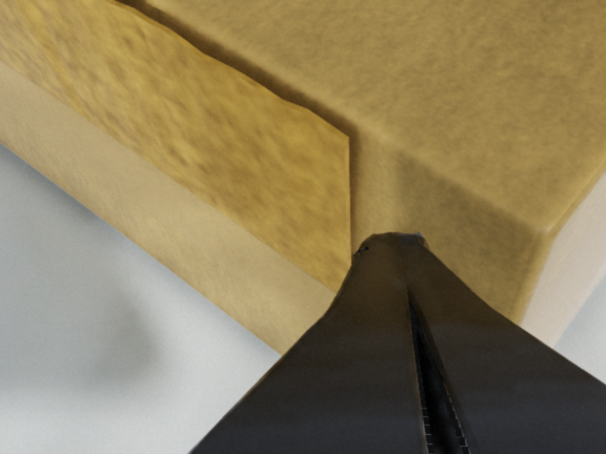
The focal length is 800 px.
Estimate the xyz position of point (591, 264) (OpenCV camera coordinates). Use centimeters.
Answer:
(6.2, 0.8, 16.9)

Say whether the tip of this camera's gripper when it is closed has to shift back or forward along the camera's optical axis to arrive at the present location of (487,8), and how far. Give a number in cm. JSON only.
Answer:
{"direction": "forward", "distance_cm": 1.9}

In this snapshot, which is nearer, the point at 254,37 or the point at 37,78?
the point at 254,37

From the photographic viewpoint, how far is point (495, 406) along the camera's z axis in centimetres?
5.7

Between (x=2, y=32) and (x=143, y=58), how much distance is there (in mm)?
58

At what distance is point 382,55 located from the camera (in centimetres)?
12.4

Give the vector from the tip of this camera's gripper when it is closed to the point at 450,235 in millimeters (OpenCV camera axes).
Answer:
(10, -5, 8)

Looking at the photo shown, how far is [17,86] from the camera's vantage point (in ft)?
0.677

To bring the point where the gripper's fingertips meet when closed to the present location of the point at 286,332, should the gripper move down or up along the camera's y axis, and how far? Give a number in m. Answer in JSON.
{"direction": "down", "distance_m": 0.019}

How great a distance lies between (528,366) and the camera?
6.4cm

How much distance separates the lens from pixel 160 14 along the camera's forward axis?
13.5 centimetres

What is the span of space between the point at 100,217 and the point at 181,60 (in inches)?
4.41

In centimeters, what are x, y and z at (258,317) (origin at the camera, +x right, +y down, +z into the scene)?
(-1.1, 2.3, 20.0)

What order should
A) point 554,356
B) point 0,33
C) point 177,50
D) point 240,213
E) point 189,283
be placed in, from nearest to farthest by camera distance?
point 554,356 < point 177,50 < point 240,213 < point 0,33 < point 189,283

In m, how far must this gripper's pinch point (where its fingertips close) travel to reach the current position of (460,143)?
0.021

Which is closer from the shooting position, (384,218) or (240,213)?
(384,218)

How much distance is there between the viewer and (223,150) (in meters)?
0.145

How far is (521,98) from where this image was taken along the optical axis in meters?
0.118

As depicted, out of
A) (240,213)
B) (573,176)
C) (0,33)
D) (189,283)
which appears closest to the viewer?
(573,176)

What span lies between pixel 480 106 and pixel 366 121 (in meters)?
0.017

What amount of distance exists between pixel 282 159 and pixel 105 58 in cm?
4.4

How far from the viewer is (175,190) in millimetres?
182

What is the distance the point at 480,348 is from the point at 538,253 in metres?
0.045

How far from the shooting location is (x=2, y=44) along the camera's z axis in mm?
189

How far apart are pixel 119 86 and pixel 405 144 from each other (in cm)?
6.8

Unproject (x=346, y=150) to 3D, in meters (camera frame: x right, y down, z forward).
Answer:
(0.006, -0.011, 0.117)
